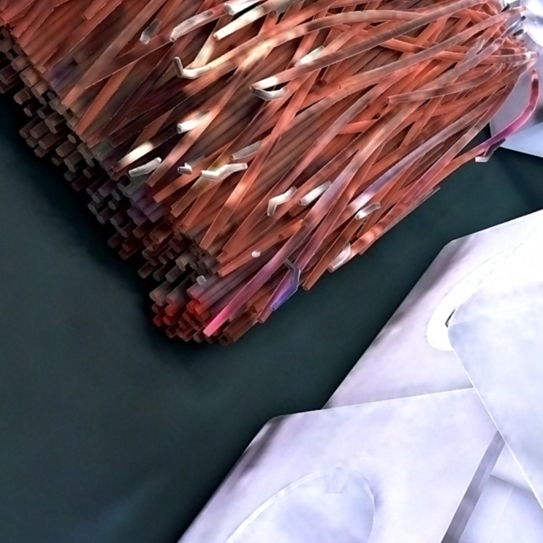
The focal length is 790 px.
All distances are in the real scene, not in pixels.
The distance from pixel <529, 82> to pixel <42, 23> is 0.152 metres.
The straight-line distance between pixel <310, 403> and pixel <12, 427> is 0.069 metres.
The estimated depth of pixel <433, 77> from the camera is 0.191 metres.
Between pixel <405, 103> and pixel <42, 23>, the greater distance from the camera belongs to pixel <405, 103>.
